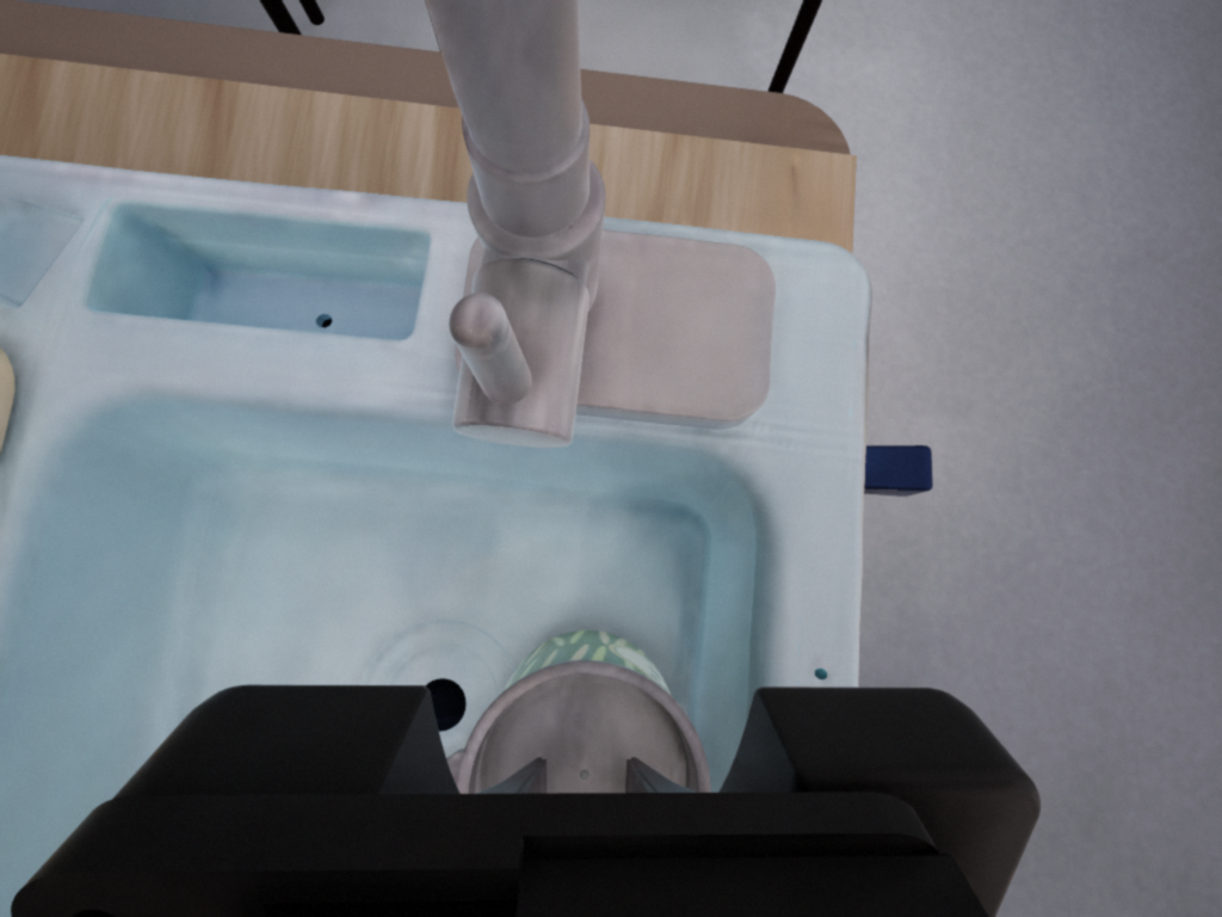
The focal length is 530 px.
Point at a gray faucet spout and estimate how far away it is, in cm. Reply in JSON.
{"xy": [544, 184], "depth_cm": 9.0}
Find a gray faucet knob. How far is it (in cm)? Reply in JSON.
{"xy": [508, 355], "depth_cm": 8.2}
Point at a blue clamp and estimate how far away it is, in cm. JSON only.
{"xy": [895, 473], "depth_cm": 19.7}
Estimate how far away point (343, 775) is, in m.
0.040
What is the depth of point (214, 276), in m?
0.196
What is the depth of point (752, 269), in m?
0.151
